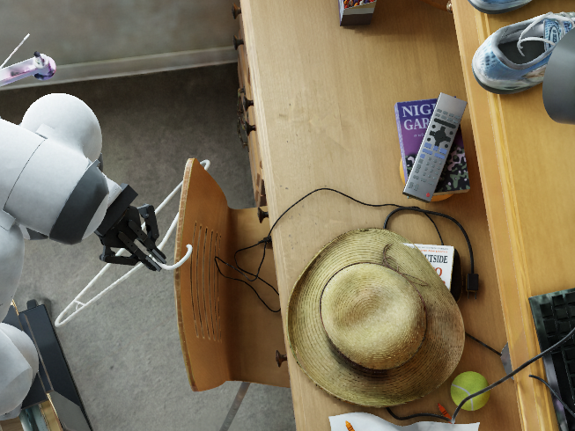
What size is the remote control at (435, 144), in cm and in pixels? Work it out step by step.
Actual size ≈ 19.2 cm
Endpoints: (415, 199), (454, 96)
Apparent size = sqrt((454 - 415)^2 + (199 - 96)^2) = 110 px
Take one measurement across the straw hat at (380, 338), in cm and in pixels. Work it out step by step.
Actual size ≈ 30.7 cm
Endpoints: (320, 248), (420, 397)
Apparent size = sqrt((420 - 320)^2 + (397 - 248)^2) = 179 px
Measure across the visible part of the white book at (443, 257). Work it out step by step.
Actual size ≈ 4.5 cm
Endpoints: (433, 266), (454, 250)
Apparent size = sqrt((454 - 433)^2 + (266 - 250)^2) = 26 px
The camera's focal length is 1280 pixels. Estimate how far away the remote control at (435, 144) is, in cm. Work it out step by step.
Distance from the camera = focal length * actual size / apparent size = 1280 * 19.2 / 110 = 223.4 cm
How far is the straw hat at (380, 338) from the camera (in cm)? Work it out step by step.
Distance from the camera = focal length * actual size / apparent size = 1280 * 30.7 / 179 = 219.5 cm
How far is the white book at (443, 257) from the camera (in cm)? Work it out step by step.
Distance from the camera = focal length * actual size / apparent size = 1280 * 4.5 / 26 = 221.5 cm
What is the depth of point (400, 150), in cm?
226.3
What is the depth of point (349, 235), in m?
2.225
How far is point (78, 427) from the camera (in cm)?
251.9
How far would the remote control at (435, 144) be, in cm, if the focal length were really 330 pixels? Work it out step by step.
Distance from the camera = focal length * actual size / apparent size = 330 * 19.2 / 110 = 57.6 cm
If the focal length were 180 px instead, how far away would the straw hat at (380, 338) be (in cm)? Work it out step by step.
Distance from the camera = focal length * actual size / apparent size = 180 * 30.7 / 179 = 30.9 cm
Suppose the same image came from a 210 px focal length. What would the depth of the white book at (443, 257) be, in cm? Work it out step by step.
Distance from the camera = focal length * actual size / apparent size = 210 * 4.5 / 26 = 36.3 cm
